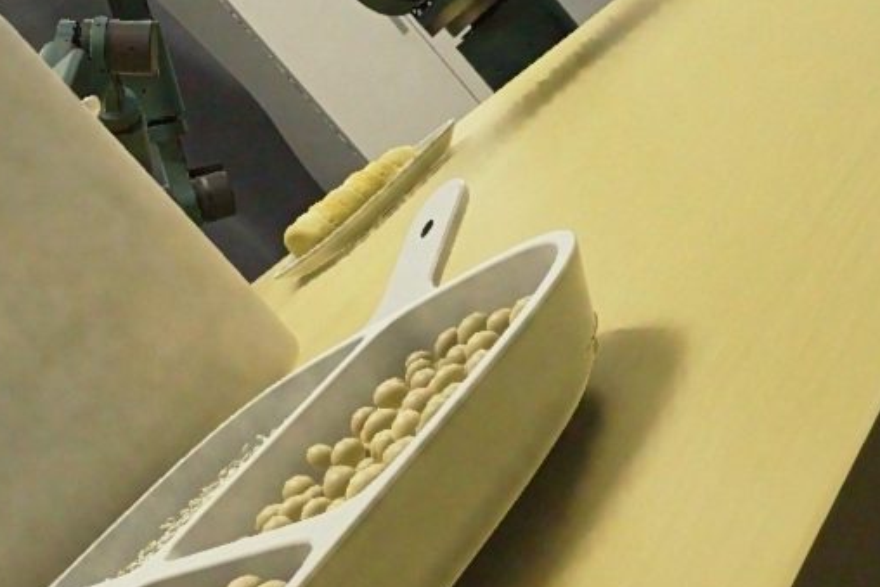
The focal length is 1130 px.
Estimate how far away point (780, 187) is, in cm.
19.2
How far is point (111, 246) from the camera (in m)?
0.34
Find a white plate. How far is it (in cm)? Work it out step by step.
Location: (439, 139)
Endpoints: (291, 278), (453, 133)
Size in the image = √((453 − 291)² + (278 − 133)²) = 217 px
Physical size ≈ 14.8 cm
Distance from the camera = focal length × physical size ÷ size in the image = 1130 × 14.8 ÷ 217 = 77.1 cm
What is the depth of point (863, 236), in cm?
15.0
